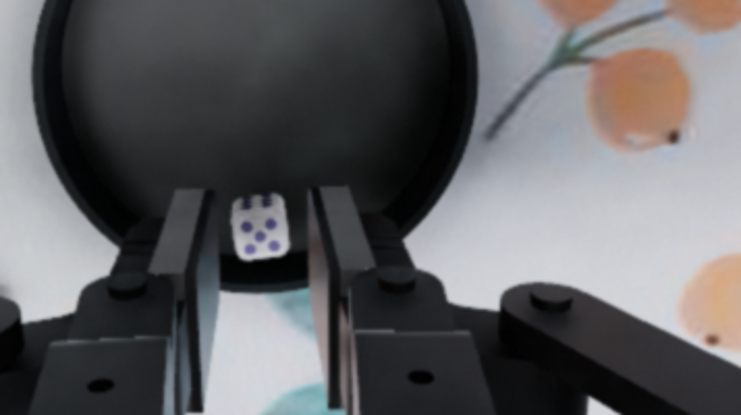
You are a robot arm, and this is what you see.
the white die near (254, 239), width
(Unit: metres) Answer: approximately 0.011 m
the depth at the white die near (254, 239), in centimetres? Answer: approximately 18.0 cm
